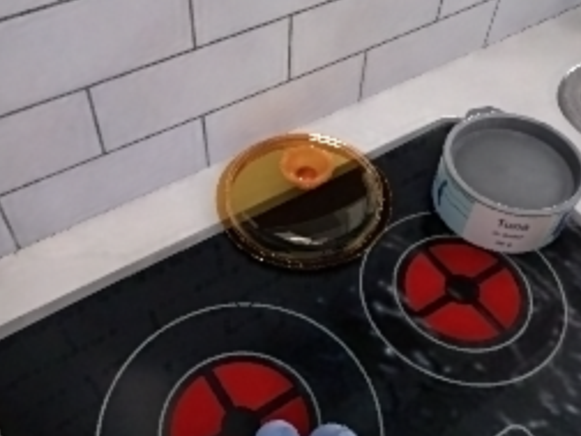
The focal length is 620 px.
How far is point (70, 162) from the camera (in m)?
0.270
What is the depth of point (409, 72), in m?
0.367
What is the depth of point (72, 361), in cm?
24.9
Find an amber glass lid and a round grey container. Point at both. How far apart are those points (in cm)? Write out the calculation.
Amber glass lid: pixel (346, 194), depth ~ 28.6 cm
Round grey container: pixel (524, 204), depth ~ 28.0 cm
Gap in the image plane ~ 8.0 cm
Depth gap = 28.6 - 28.0 = 0.6 cm
Distance = sqrt(gap in the image plane**2 + depth gap**2) = sqrt(8.0**2 + 0.6**2) = 8.0 cm
